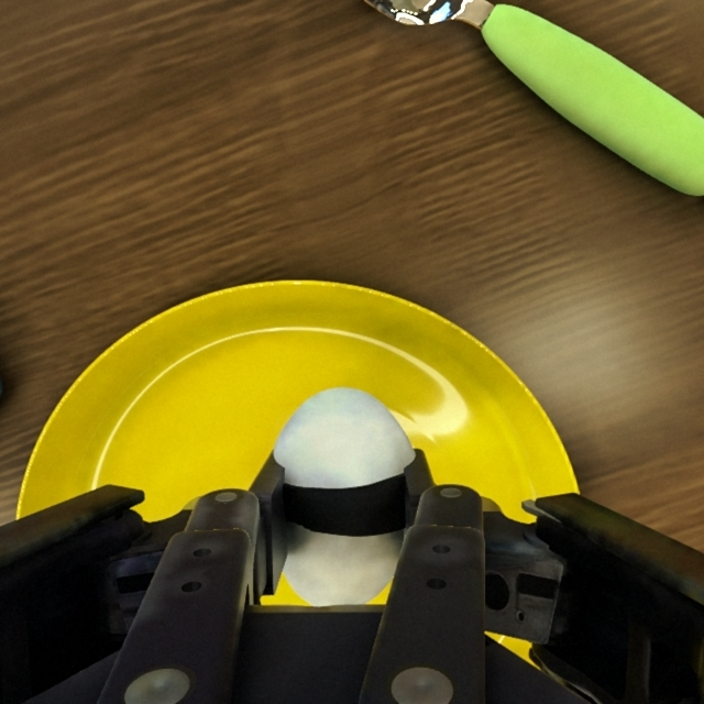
the green handled spoon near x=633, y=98 depth along approach from fingertips: 1.2 inches
Tool tip up/down in camera frame to the green handled spoon: up
the green handled spoon side relative to gripper (left/right): right
